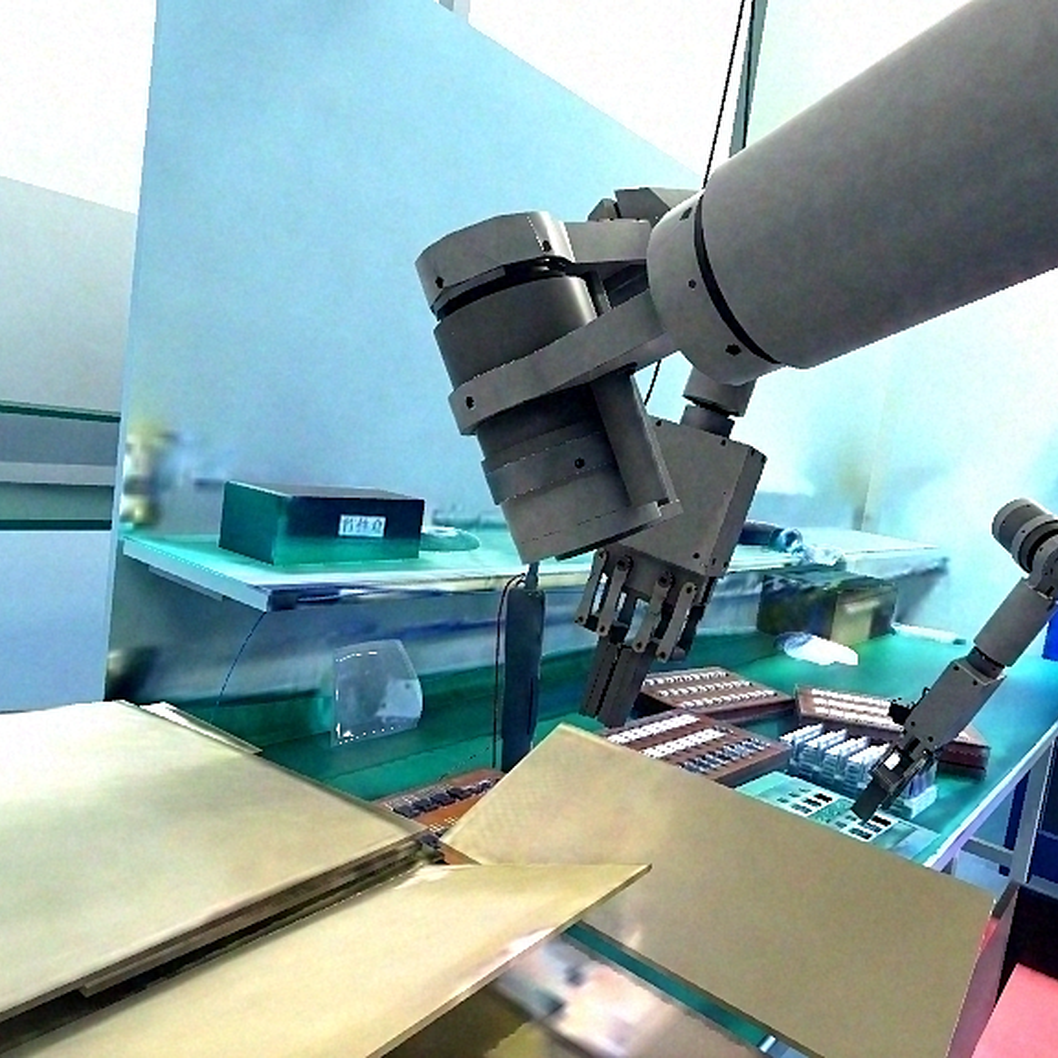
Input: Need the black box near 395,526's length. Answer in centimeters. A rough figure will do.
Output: Somewhere around 22cm.
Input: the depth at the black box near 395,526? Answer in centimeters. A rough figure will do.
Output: Its depth is about 100cm.
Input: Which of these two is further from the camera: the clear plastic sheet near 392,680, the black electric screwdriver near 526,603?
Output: The clear plastic sheet is farther.
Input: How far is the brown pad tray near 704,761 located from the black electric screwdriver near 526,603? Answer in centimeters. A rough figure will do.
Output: 32cm or so.
